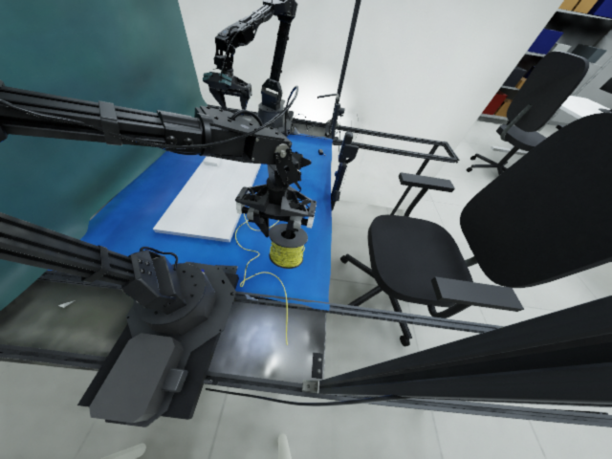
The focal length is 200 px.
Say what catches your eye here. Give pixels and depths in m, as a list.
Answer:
- spool (295, 245): 0.445 m

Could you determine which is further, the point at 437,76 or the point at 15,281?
the point at 437,76

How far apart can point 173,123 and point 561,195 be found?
42.72 inches

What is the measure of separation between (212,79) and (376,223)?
91.8cm

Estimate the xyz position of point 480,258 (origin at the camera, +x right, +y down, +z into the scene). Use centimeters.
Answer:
(75.5, 12.6, 87.8)

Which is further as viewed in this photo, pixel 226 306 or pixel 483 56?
pixel 483 56

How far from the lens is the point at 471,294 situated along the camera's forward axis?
2.096 ft

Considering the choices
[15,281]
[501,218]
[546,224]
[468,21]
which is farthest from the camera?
[468,21]

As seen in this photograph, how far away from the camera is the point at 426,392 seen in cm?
10.2

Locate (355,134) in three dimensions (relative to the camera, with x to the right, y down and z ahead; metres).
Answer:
(0.335, -0.646, 1.380)

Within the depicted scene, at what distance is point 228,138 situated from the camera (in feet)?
0.799

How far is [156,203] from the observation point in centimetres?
67.5

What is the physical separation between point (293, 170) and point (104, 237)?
2.023ft

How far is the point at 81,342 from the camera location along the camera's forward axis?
1.381 feet

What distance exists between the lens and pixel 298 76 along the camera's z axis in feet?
3.817

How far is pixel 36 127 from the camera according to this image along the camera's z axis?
0.153m

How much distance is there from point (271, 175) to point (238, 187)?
0.449 meters

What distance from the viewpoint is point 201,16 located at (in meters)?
1.012
